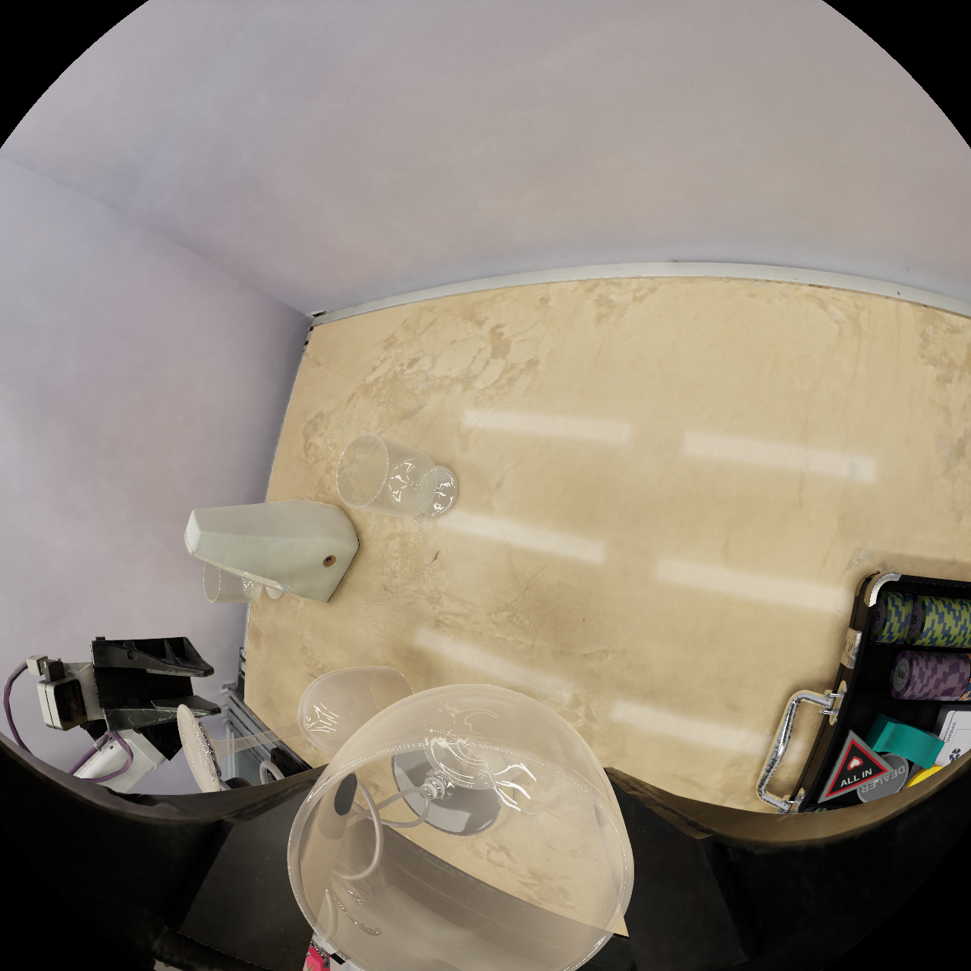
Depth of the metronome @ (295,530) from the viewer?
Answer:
42.1 cm
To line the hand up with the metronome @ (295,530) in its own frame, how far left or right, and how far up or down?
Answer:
left 20.9 cm, down 6.0 cm
